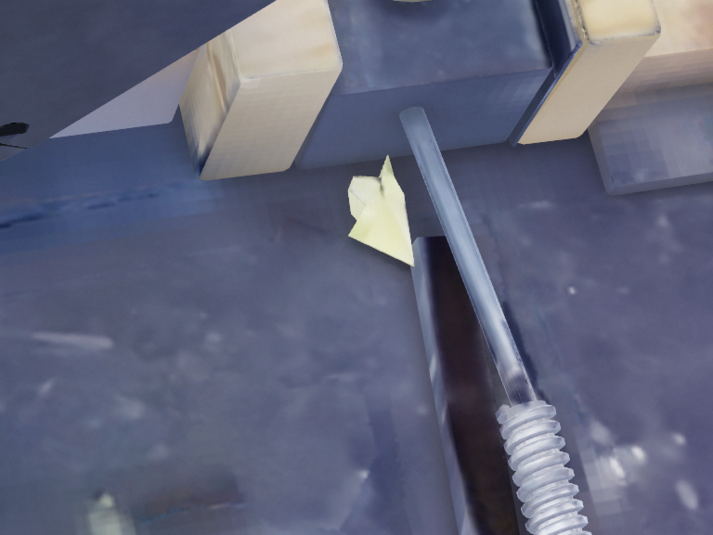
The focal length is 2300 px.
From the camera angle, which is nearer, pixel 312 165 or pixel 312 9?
pixel 312 9

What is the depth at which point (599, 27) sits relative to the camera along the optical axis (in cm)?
52.2

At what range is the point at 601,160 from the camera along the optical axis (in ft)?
1.88

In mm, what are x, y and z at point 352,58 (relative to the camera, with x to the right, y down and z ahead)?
(-1, -48, 521)

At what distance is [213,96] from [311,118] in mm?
23

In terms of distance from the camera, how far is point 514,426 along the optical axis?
50.7 cm

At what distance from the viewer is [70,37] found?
318 millimetres

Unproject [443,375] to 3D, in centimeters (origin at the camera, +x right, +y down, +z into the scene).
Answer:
(2.0, 2.5, 53.4)

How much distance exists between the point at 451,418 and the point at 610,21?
3.86 inches

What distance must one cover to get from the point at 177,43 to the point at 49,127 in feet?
0.10

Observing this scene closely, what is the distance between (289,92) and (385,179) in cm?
5.3

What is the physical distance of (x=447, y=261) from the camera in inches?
21.47

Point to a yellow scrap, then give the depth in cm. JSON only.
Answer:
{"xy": [368, 199], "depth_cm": 55.0}

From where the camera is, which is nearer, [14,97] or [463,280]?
[14,97]

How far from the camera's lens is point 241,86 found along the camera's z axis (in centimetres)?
50.1

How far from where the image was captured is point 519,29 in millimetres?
533

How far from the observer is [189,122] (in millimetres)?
545

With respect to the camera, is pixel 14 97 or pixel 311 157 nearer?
pixel 14 97
